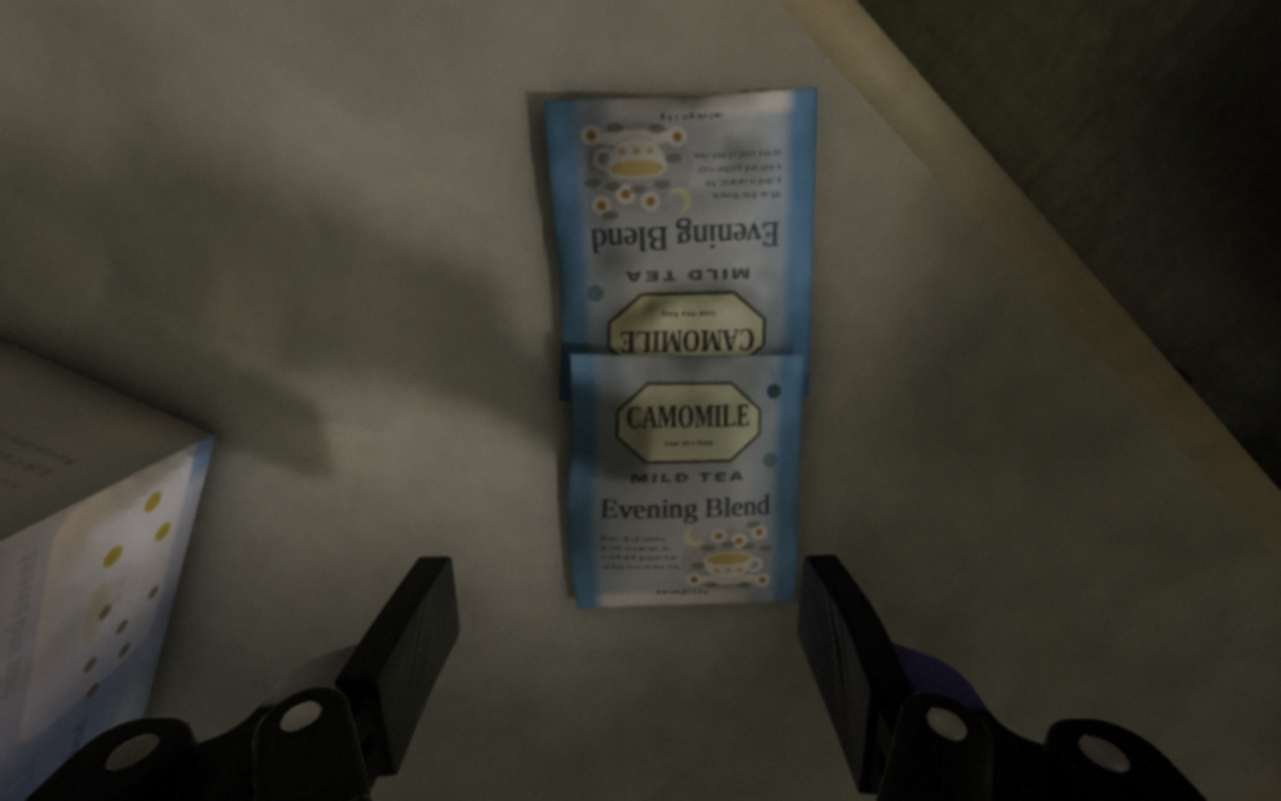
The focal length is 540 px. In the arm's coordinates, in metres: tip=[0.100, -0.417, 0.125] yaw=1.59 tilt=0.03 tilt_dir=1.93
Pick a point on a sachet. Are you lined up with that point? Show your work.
Sachet: pixel (728, 461)
Going straight down, the gripper lands at: (630, 517)
Gap right in the picture ≈ 0.028 m
Gap up in the picture ≈ 0.018 m
Picture right, in the arm's axes = (cos(yaw), sin(yaw)) = (cos(1.59), sin(1.59)) = (-0.019, 1.000)
Picture up, in the arm's axes = (-sin(yaw), cos(yaw)) = (-1.000, -0.019)
Move = gap right * picture right + gap up * picture up = 0.028 * (-0.019, 1.000) + 0.018 * (-1.000, -0.019) = (-0.019, 0.028) m
New position = tip + move = (0.100, -0.417) + (-0.019, 0.028) = (0.081, -0.389) m
Length of the move = sqrt((-0.019)^2 + 0.028^2) = 0.034 m
Lined up (within 0.02 m)? 0.034 >= 0.02, so no
